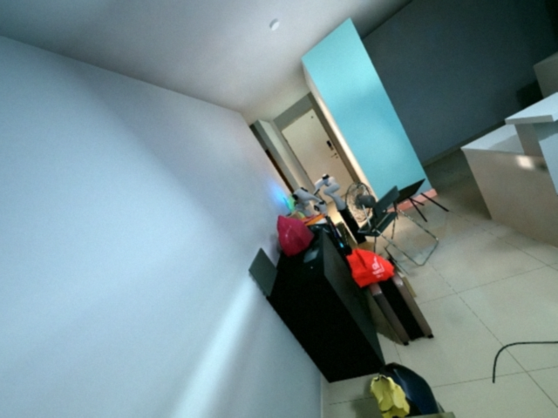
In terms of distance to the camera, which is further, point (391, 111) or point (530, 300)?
point (391, 111)

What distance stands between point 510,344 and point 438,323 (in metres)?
0.371

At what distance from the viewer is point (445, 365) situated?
51.68 inches

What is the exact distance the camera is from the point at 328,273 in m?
1.383

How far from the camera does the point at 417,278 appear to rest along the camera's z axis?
1990 mm

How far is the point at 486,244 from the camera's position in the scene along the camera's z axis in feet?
6.167

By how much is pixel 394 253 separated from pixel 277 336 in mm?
1812

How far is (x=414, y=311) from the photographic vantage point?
1.407 m

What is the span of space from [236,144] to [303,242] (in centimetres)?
152.9

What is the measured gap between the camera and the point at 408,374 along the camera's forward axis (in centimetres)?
107.5

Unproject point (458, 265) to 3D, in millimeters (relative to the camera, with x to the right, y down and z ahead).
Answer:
(1656, 520, 1863)

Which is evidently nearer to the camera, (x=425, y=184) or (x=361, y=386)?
(x=361, y=386)

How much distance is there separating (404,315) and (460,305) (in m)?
0.538

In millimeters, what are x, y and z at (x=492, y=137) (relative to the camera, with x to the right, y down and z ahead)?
(1872, -632, 1771)

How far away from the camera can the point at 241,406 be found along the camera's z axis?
36.60 inches

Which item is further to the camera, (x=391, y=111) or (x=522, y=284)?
(x=391, y=111)

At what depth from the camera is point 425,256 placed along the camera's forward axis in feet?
7.084

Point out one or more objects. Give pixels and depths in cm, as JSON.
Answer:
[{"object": "suitcase", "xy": [391, 303], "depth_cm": 141.7}, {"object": "black fan", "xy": [365, 201], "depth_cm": 228.2}, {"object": "red plastic bag", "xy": [288, 232], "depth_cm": 180.6}]
